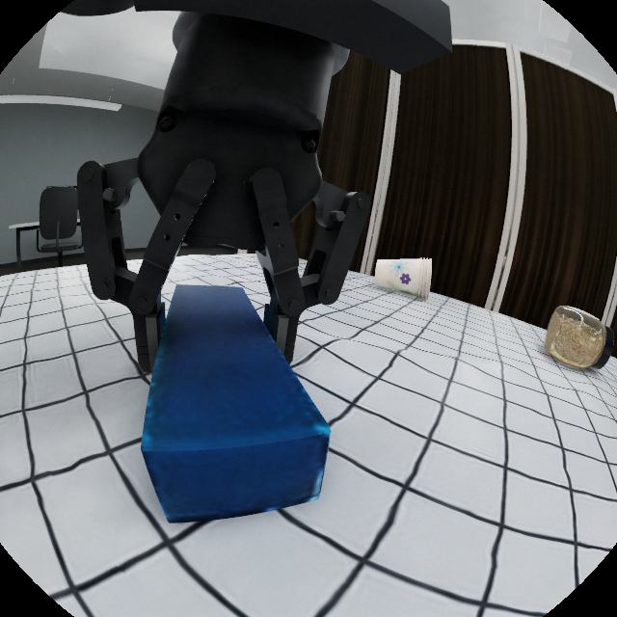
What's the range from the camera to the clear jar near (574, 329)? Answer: 21.1 cm
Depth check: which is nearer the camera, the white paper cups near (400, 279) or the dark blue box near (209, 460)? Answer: the dark blue box
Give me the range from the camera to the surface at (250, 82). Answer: 6.4 cm
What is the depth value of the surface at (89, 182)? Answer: 7.3 cm
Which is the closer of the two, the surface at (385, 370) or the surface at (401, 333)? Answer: the surface at (385, 370)
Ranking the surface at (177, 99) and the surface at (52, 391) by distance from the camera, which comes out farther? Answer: the surface at (52, 391)
